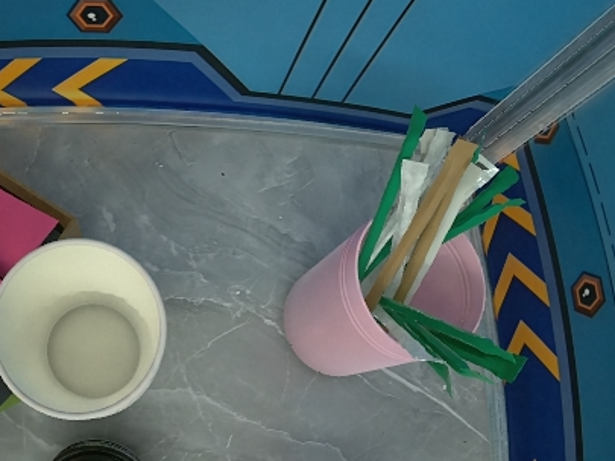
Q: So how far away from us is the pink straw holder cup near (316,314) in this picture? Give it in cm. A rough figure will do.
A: 35
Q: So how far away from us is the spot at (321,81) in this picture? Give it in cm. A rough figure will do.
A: 48
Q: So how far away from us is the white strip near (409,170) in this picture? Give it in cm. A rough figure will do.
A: 27
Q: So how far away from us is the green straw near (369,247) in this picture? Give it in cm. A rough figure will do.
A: 32
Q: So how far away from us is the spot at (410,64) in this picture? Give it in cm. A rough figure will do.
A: 47
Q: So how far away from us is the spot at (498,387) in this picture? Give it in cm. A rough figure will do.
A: 54
